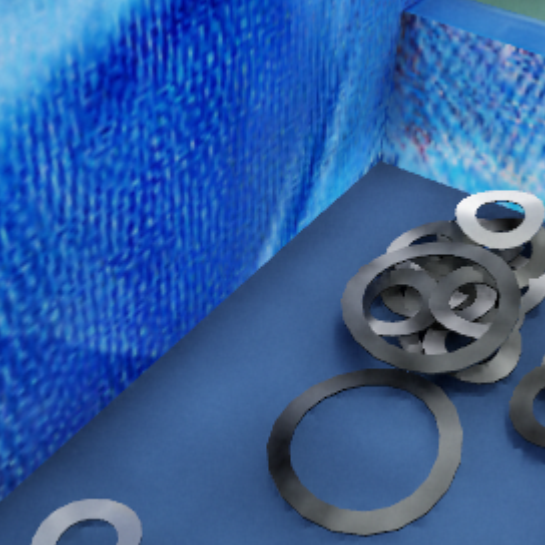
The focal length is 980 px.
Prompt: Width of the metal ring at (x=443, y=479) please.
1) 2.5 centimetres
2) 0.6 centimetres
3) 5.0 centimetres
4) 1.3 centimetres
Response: 1) 2.5 centimetres

